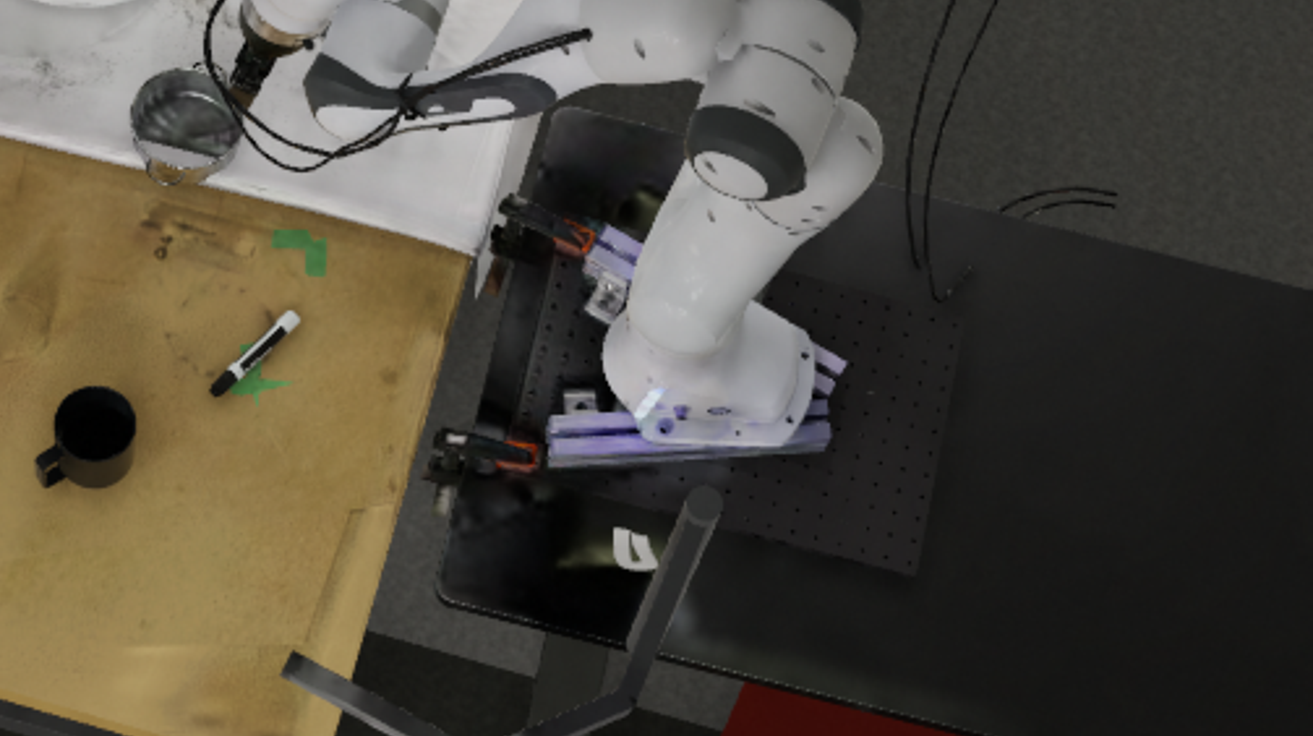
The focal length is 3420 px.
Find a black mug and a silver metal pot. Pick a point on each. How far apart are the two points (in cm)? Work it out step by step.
Black mug: pixel (97, 413), depth: about 350.6 cm
Silver metal pot: pixel (178, 103), depth: about 370.0 cm
Gap in the image plane: about 33.0 cm
Depth gap = 370.0 - 350.6 = 19.4 cm
Straight-line distance = sqrt(gap in the image plane^2 + depth gap^2) = sqrt(33.0^2 + 19.4^2) = 38.3 cm
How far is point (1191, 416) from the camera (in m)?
3.646
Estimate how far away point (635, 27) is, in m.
2.911
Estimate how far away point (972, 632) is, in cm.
351.9
